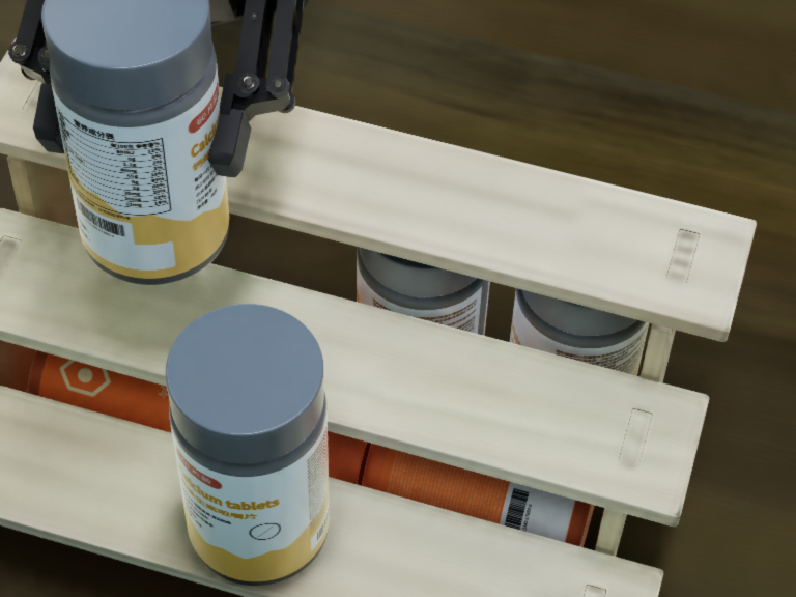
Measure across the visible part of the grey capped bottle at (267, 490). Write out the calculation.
True size ≈ 5.1 cm
Opposite edges: (182, 497), (328, 486)
Apparent size = sqrt((328 - 182)^2 + (497 - 486)^2) = 146 px
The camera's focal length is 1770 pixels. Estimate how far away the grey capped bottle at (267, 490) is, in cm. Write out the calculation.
Depth = focal length * true size / apparent size = 1770 * 5.1 / 146 = 61.8 cm
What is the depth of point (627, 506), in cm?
63.1
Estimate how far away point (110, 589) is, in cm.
69.6
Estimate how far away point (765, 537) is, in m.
0.716
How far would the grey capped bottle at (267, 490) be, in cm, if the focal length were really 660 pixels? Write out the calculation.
Depth = focal length * true size / apparent size = 660 * 5.1 / 146 = 23.1 cm
